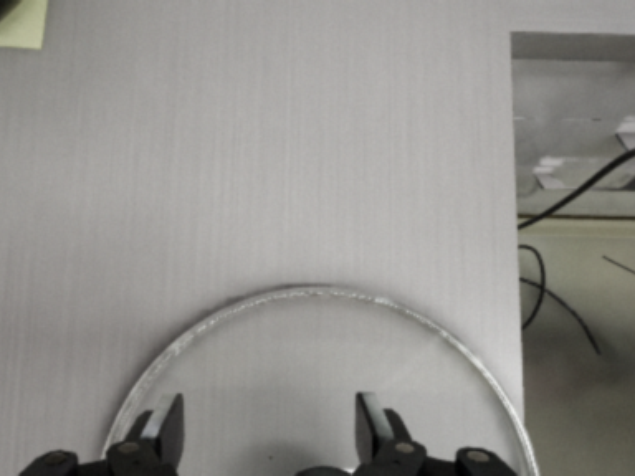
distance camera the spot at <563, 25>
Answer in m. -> 0.366 meters
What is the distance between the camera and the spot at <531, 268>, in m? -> 1.299 meters
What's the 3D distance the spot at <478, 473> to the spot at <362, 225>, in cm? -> 20.6 centimeters
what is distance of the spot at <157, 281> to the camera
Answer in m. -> 0.321 meters
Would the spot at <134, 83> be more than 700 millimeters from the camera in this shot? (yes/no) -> no
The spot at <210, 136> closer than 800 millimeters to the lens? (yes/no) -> yes
